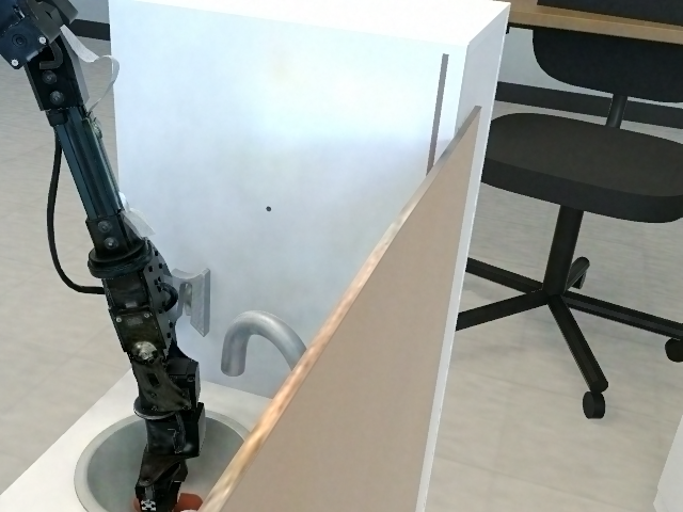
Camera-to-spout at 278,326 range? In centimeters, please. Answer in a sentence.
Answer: The spout at 278,326 has a depth from the camera of 58.2 centimetres.
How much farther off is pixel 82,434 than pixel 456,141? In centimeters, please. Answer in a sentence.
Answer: With pixel 456,141 set to zero depth, pixel 82,434 sits at 10.7 centimetres.
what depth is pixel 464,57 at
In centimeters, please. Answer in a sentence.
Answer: Pixel 464,57 is at a depth of 56.7 centimetres.
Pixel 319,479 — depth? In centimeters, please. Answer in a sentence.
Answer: From where the picture was taken, pixel 319,479 is about 36.0 centimetres away.
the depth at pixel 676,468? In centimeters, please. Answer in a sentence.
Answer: Seen from the camera, pixel 676,468 lies at a depth of 127.7 centimetres.
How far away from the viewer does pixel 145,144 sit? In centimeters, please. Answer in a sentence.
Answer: The depth of pixel 145,144 is 68.8 centimetres.
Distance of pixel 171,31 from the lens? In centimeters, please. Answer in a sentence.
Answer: The range from the camera to pixel 171,31 is 63.5 centimetres.
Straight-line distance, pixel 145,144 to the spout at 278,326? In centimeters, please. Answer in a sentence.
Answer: The straight-line distance between pixel 145,144 and the spout at 278,326 is 23.0 centimetres.
